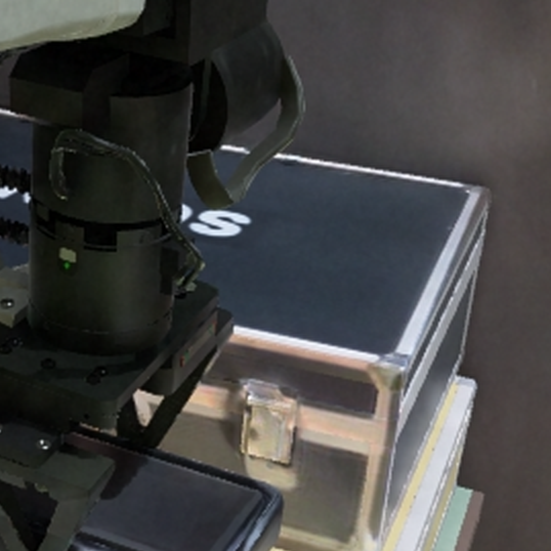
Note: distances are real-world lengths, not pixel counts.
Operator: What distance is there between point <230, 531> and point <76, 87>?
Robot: 205 mm
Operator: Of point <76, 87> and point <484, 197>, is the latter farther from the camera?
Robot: Yes
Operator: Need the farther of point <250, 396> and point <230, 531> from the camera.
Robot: Point <250, 396>
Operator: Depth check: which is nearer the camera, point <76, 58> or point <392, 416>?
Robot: Point <76, 58>
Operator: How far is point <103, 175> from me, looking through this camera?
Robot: 404 mm
